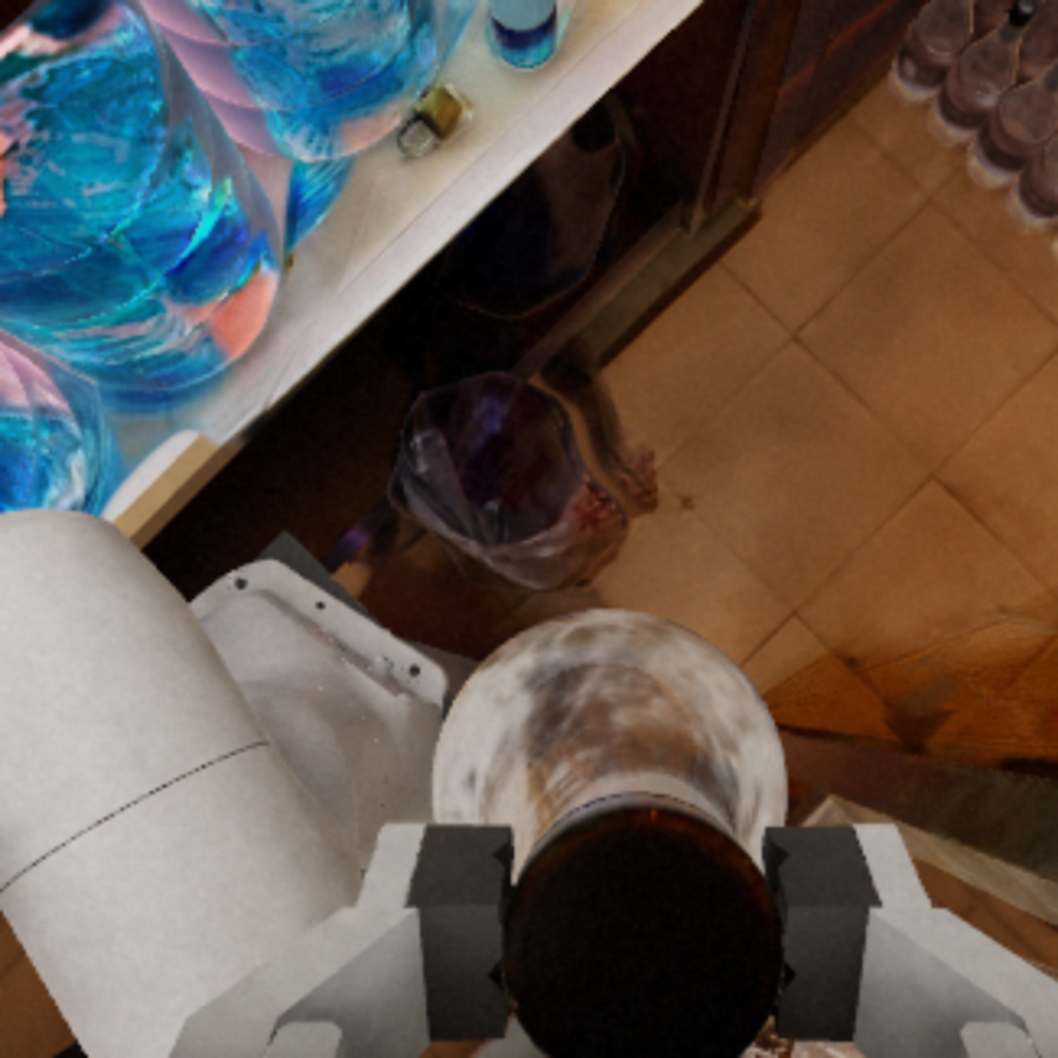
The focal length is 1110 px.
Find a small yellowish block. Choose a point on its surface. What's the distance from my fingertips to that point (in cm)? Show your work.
Where the fingertips would meet: at (637, 865), depth ≈ 13.2 cm
Small yellowish block: at (447, 112), depth ≈ 102.6 cm
Ahead = object depth - fingertip depth = 102.6 - 13.2 = 89.4 cm
Right of the fingertips ≈ -15.0 cm
Down from the fingertips ≈ -50.2 cm
Distance = sqrt(ahead^2 + right^2 + down^2) = sqrt(89.4^2 + (-15.0)^2 + (-50.2)^2) = 103.6 cm
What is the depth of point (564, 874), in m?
0.11
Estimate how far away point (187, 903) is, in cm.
37.1
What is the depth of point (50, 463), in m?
0.94
